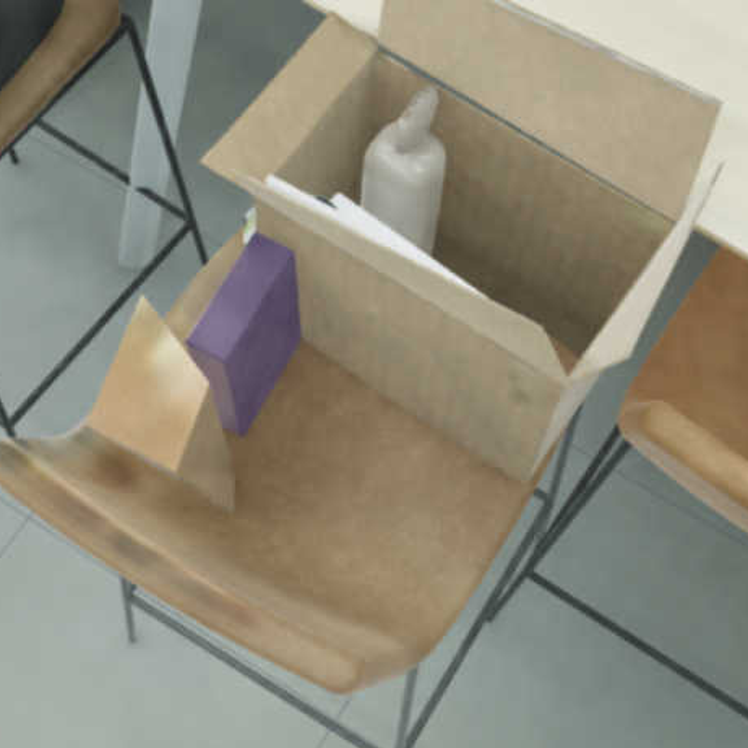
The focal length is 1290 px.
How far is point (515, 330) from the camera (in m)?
1.050
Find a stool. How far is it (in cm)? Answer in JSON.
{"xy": [688, 412], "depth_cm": 137.5}
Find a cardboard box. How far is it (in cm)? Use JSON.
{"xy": [594, 263], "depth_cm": 131.2}
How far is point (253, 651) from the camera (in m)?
1.040
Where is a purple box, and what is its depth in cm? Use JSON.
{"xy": [229, 339], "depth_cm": 118.3}
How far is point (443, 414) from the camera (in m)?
1.326
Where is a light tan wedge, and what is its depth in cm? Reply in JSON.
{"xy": [161, 382], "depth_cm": 113.3}
